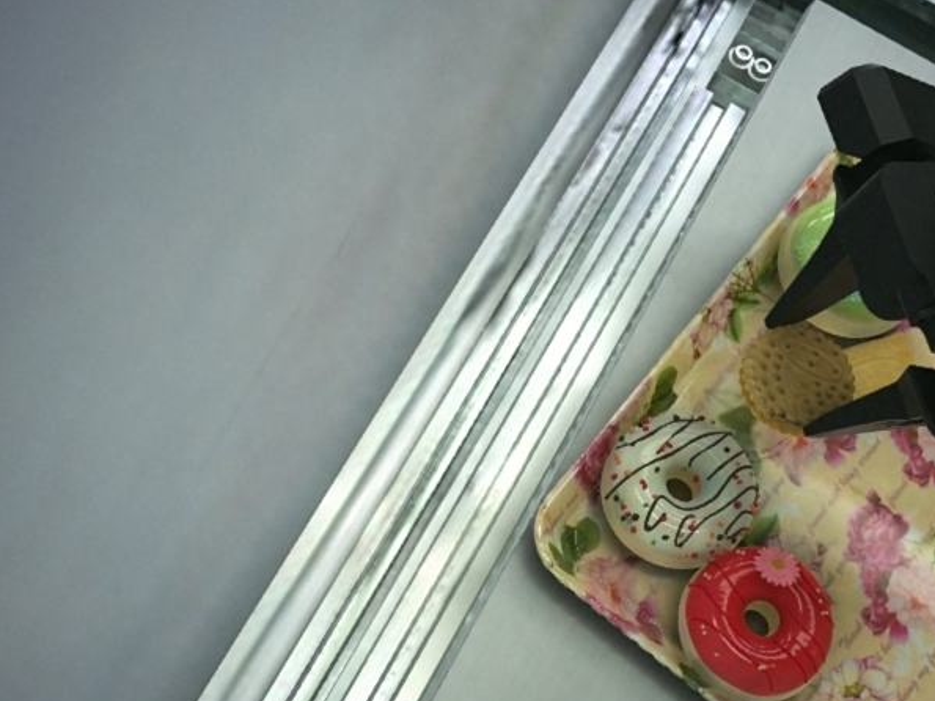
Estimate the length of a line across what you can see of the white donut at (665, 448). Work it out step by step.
Actual size: about 6.8 cm
Edges: (620, 539), (736, 441)
Size in pixels = sqrt((736 - 620)^2 + (539 - 441)^2) = 152 px
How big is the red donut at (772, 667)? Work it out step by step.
Actual size: about 6.6 cm
Edges: (700, 568), (812, 680)
Size in pixels = sqrt((812 - 700)^2 + (680 - 568)^2) = 158 px
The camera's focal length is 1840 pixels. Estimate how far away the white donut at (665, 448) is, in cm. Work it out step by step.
Depth = focal length * actual size / size in pixels = 1840 * 6.8 / 152 = 82.3 cm
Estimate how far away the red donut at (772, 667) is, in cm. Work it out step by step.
Depth = focal length * actual size / size in pixels = 1840 * 6.6 / 158 = 76.9 cm
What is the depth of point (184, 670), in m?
0.700
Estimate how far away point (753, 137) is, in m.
0.916
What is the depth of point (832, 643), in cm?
81.4
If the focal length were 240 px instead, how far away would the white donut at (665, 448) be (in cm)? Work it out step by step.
Depth = focal length * actual size / size in pixels = 240 * 6.8 / 152 = 10.7 cm
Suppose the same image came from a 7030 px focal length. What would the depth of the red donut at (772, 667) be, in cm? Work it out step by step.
Depth = focal length * actual size / size in pixels = 7030 * 6.6 / 158 = 293.7 cm
